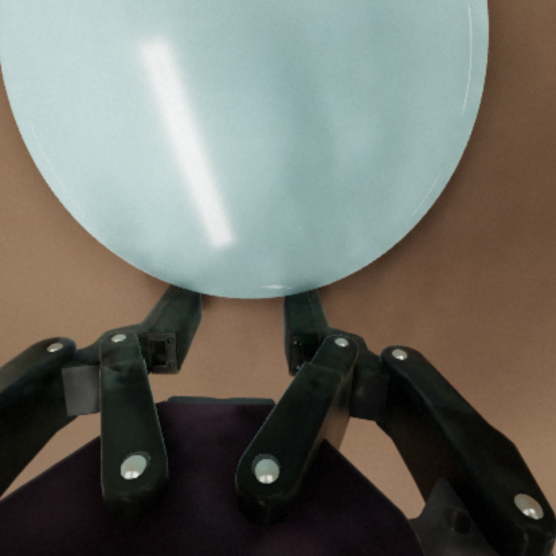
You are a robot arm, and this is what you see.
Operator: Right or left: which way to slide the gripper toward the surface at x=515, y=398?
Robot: right
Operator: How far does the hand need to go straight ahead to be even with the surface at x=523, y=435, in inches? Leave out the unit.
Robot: 1.0
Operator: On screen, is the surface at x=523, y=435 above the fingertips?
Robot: no
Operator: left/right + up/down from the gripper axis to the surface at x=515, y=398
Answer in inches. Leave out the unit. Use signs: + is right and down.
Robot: [6.7, 3.0]
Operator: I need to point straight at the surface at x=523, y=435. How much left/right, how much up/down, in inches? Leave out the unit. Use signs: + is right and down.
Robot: [7.4, 4.4]
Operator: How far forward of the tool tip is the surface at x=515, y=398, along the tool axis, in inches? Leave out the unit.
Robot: 0.7
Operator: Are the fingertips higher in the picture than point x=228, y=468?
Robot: yes
